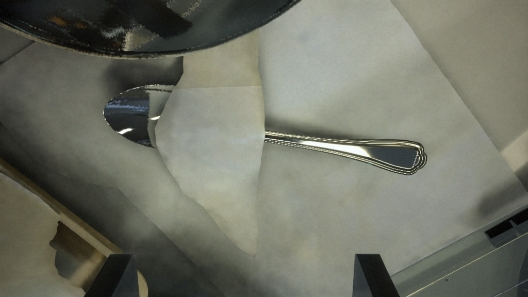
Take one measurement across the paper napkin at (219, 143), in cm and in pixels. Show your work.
Physical size ≈ 5.5 cm
Edges: (156, 143), (263, 143)
Apparent size = 263 − 156 = 107 px
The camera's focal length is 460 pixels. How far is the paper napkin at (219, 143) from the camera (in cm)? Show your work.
Distance = focal length × physical size ÷ apparent size = 460 × 5.5 ÷ 107 = 23.6 cm
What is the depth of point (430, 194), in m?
0.262
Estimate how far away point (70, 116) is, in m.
0.247
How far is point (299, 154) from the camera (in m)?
0.255
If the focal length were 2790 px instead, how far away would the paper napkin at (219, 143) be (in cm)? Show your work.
Distance = focal length × physical size ÷ apparent size = 2790 × 5.5 ÷ 107 = 143.4 cm
